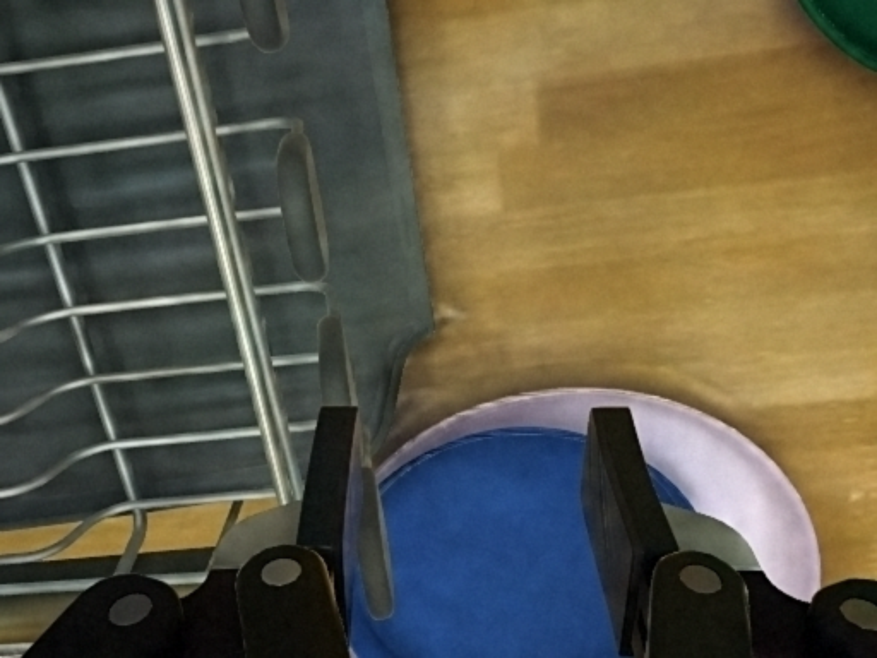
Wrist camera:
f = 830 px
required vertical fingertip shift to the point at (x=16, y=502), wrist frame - 16 centimetres down
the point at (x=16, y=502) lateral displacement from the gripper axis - 20 centimetres left
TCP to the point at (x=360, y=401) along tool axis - 19 centimetres
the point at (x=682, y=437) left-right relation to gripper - right
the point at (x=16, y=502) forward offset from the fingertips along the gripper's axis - 17 centimetres
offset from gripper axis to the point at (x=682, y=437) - 11 centimetres right, 14 centimetres down
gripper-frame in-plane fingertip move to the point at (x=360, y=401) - 4 centimetres left, 11 centimetres down
